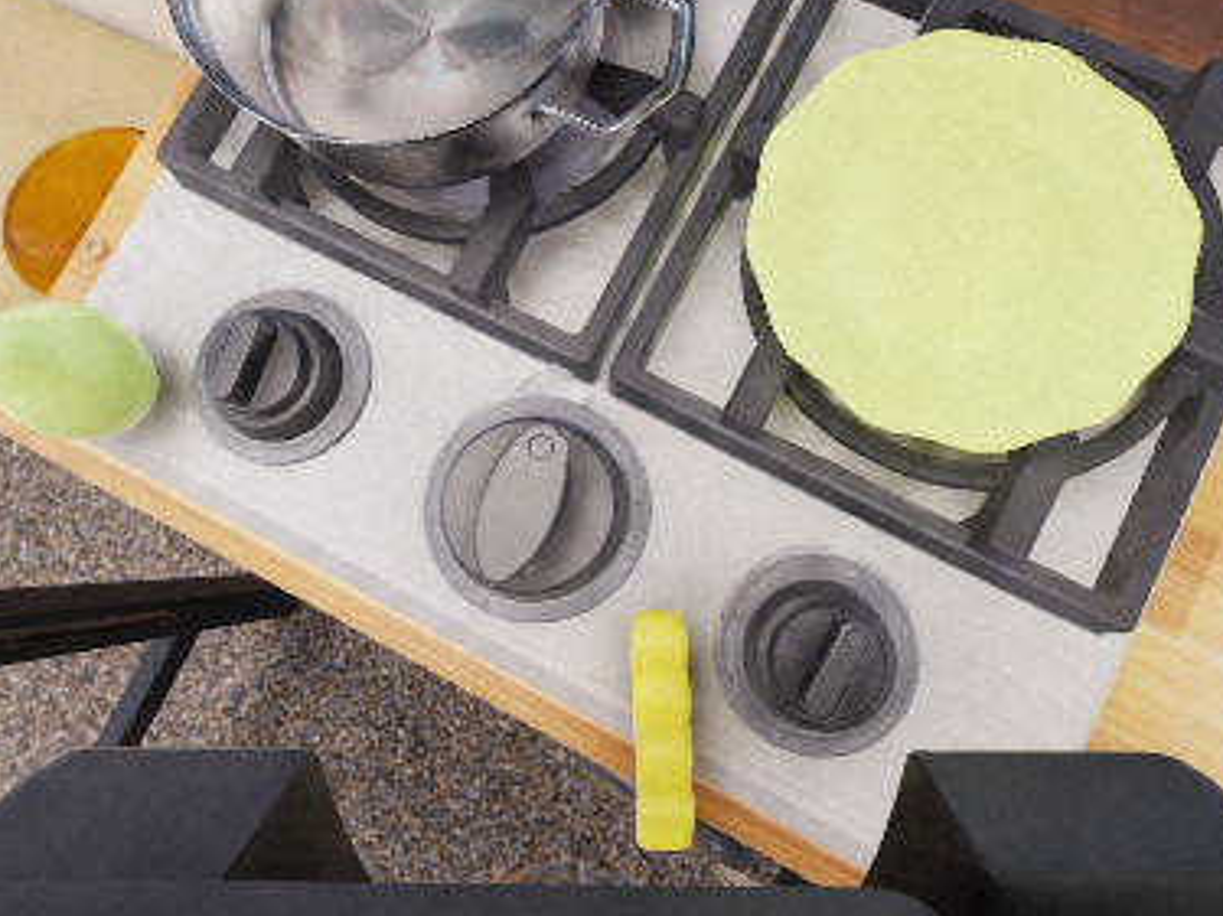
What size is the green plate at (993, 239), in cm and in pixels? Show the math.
Actual size ≈ 9.5 cm
Edge pixels: (811, 95), (1139, 384)
Size in the image = √((1139 - 811)² + (384 - 95)²) = 437 px
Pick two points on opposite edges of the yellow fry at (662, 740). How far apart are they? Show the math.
Actual size ≈ 5.4 cm
Edge pixels: (658, 609), (666, 850)
Size in the image = √((666 - 658)² + (850 - 609)²) = 241 px
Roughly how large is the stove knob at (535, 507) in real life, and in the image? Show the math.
Actual size ≈ 4.5 cm
Edge pixels: (466, 576), (600, 443)
Size in the image = √((600 - 466)² + (576 - 443)²) = 189 px
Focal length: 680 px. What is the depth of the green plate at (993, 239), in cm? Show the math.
Depth = focal length · actual size / size in the image = 680 · 9.5 / 437 = 14.8 cm
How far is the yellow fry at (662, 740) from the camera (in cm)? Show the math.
Depth = focal length · actual size / size in the image = 680 · 5.4 / 241 = 15.2 cm
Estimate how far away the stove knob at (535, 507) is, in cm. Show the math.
Depth = focal length · actual size / size in the image = 680 · 4.5 / 189 = 16.2 cm
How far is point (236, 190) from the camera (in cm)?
18.2
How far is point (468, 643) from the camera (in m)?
0.178
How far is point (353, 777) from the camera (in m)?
0.701
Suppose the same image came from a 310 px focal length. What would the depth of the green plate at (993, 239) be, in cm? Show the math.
Depth = focal length · actual size / size in the image = 310 · 9.5 / 437 = 6.7 cm
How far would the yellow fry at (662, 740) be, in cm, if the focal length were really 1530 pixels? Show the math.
Depth = focal length · actual size / size in the image = 1530 · 5.4 / 241 = 34.3 cm
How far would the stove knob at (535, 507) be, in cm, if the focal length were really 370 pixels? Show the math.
Depth = focal length · actual size / size in the image = 370 · 4.5 / 189 = 8.8 cm
